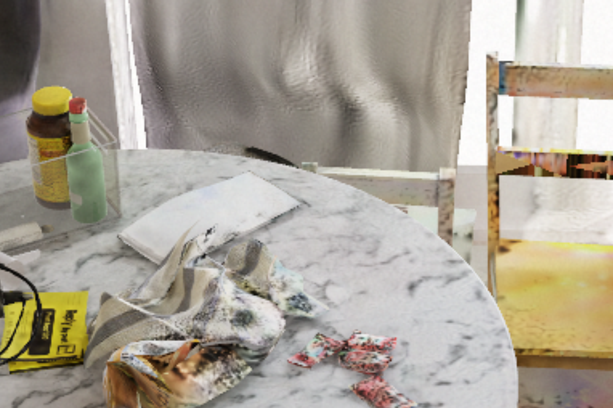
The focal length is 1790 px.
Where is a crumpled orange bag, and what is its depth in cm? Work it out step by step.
Pixel: (204, 376)
Opposite edges: (104, 395), (234, 350)
Size in pixels = √((234 - 104)² + (395 - 350)²) = 138 px
True size ≈ 17.4 cm
Distance = focal length × true size / size in pixels = 1790 × 17.4 / 138 = 225.7 cm
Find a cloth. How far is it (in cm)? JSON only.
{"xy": [249, 278], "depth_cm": 227.7}
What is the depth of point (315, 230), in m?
2.431
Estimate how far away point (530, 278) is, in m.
3.190
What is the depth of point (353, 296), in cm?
230.1
